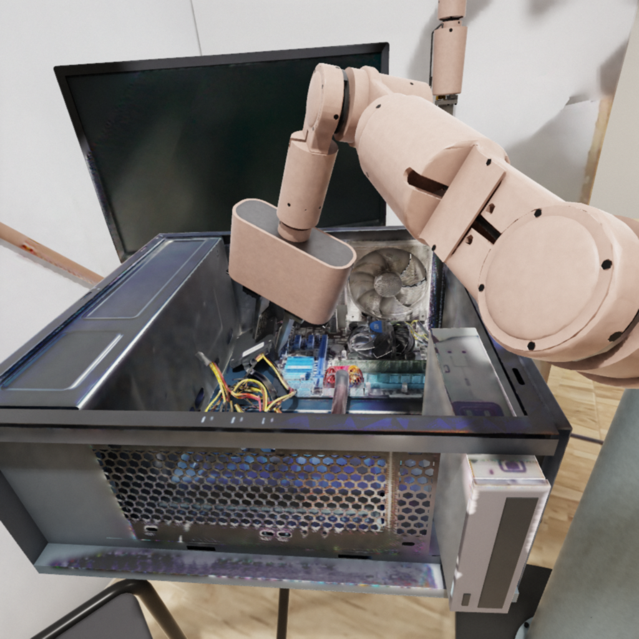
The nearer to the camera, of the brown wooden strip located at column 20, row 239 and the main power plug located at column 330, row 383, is the main power plug.
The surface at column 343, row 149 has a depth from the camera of 82.5cm.
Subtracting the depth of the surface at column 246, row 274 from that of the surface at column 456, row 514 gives -22.1cm.
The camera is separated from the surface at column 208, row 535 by 37.1cm.
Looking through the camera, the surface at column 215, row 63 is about 70.6cm away.
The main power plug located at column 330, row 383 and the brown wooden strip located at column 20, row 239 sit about 63.5cm from each other.
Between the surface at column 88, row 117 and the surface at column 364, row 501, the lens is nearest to the surface at column 364, row 501.
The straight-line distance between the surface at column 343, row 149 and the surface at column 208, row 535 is 71.1cm.
